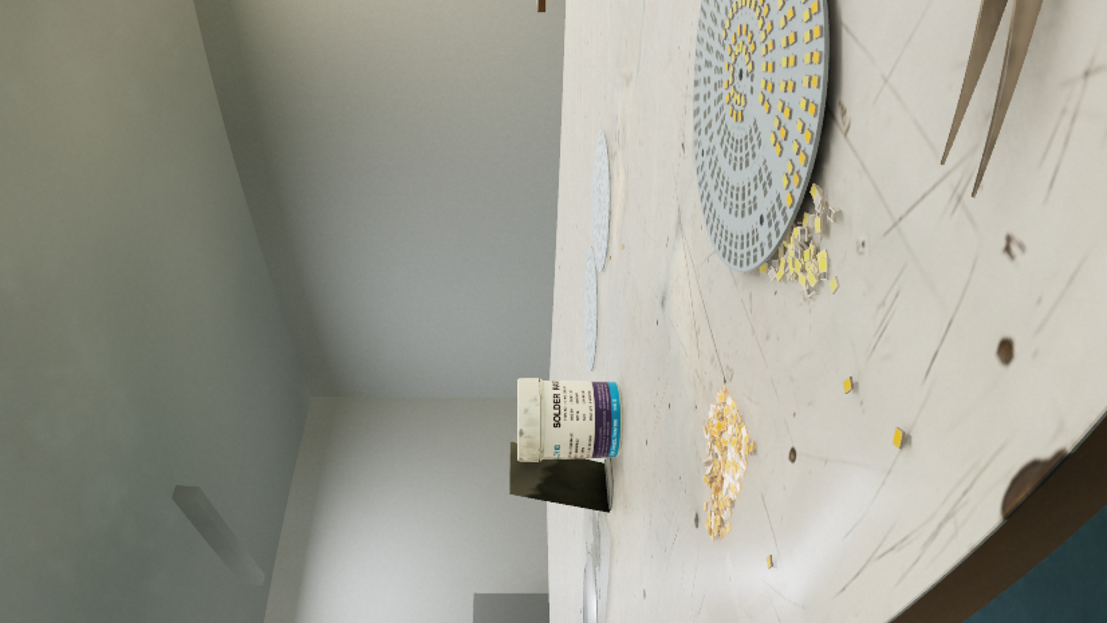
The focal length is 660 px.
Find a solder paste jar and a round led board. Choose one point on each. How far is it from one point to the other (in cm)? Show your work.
Solder paste jar: pixel (564, 426), depth ≈ 46.3 cm
Round led board: pixel (749, 31), depth ≈ 17.5 cm
Gap in the image plane ≈ 14.9 cm
Depth gap = 46.3 - 17.5 = 28.8 cm
Distance = √(gap in the image plane² + depth gap²) = √(14.9² + 28.8²) = 32.4 cm
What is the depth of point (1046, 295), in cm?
7.2
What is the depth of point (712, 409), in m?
0.235
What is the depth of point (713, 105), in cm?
22.2
